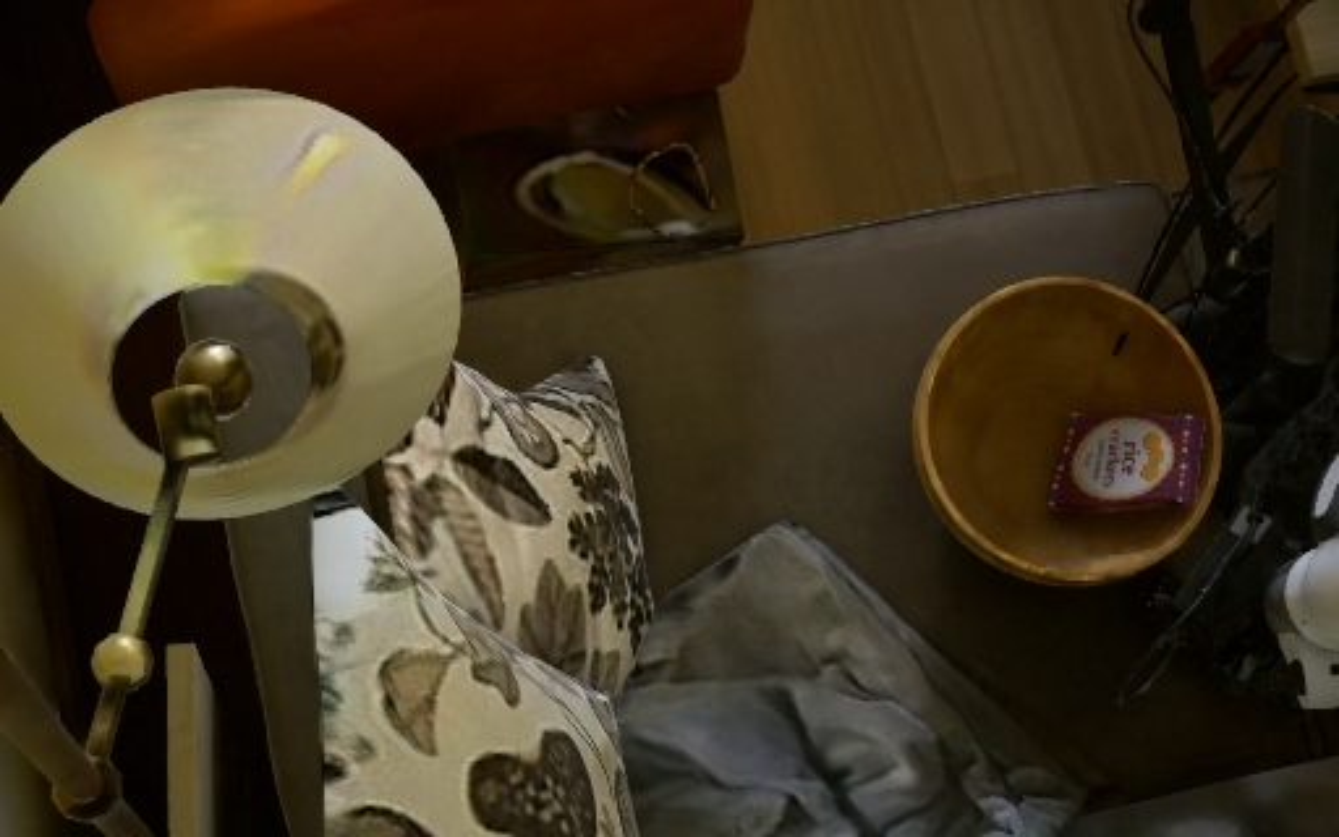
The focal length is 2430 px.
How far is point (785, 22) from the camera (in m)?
2.861
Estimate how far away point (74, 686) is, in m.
2.486
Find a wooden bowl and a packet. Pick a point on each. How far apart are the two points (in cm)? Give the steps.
Wooden bowl: pixel (1031, 364), depth ≈ 227.6 cm
Packet: pixel (1086, 479), depth ≈ 222.5 cm
Gap in the image plane ≈ 11.4 cm
Depth gap = 227.6 - 222.5 = 5.1 cm
Distance = sqrt(gap in the image plane^2 + depth gap^2) = sqrt(11.4^2 + 5.1^2) = 12.5 cm
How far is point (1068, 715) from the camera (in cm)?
223.8
